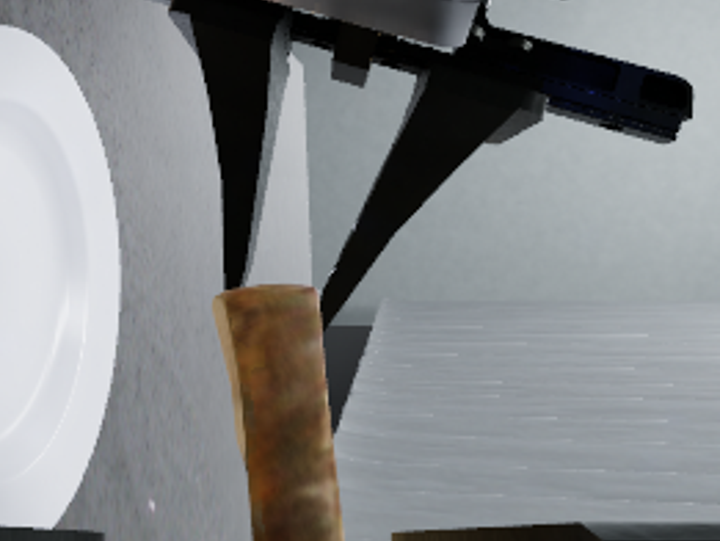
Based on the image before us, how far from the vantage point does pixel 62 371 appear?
0.37m

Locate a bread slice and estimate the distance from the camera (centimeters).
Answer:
(293, 407), 14.6 centimeters

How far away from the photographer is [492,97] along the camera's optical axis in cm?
19.4

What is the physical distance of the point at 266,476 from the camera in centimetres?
14.6

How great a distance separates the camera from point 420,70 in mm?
220

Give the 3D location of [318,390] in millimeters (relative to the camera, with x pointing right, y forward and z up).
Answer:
(-8, 147, -20)

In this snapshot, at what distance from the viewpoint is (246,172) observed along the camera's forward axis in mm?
210

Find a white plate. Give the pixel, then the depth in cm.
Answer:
(34, 351), 35.0 cm

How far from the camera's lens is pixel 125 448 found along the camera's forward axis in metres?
0.48

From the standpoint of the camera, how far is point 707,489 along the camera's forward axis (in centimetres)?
139.3

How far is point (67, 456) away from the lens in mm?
353
